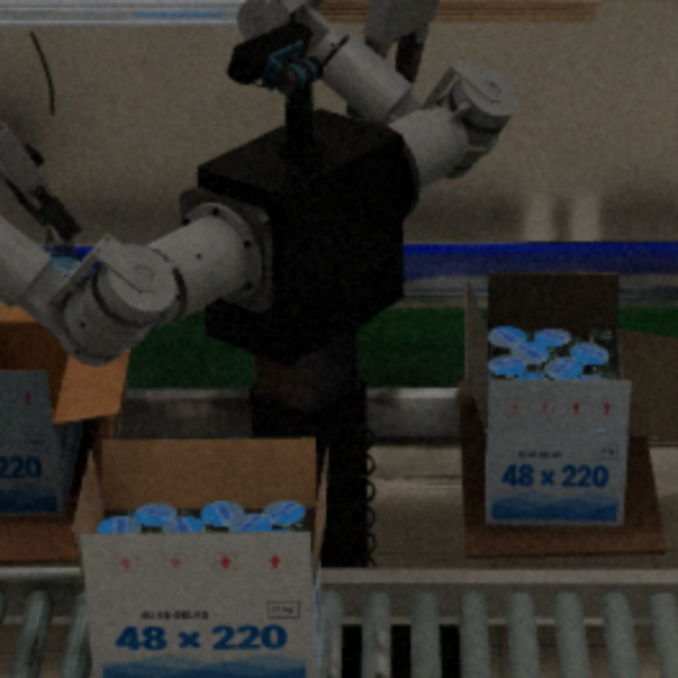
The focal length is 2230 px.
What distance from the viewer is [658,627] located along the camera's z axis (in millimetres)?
3279

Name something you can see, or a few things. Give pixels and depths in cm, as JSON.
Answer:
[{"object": "white printed box", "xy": [558, 401], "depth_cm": 333.6}, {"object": "filled carton", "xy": [227, 566], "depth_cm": 304.0}]

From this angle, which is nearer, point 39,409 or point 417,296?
point 39,409

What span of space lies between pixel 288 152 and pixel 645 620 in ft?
2.918

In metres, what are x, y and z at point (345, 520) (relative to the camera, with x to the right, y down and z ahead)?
(0.010, 0.294, 3.618)

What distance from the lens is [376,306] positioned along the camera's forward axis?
3.486m

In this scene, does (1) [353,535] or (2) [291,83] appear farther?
(1) [353,535]

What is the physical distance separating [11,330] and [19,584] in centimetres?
50.7

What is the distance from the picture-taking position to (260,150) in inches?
132.21

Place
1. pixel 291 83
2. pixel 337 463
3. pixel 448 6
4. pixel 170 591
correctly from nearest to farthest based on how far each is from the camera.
pixel 170 591, pixel 291 83, pixel 337 463, pixel 448 6

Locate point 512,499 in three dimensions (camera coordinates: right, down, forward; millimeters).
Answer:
(268, 248, 3440)

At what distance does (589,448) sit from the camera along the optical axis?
3383 millimetres

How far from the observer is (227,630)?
3.095 m

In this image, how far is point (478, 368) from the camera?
3.458 m

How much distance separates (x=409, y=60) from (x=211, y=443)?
0.956 meters

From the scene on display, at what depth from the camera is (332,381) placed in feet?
11.451

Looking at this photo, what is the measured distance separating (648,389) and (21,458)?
981 mm

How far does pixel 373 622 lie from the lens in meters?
3.293
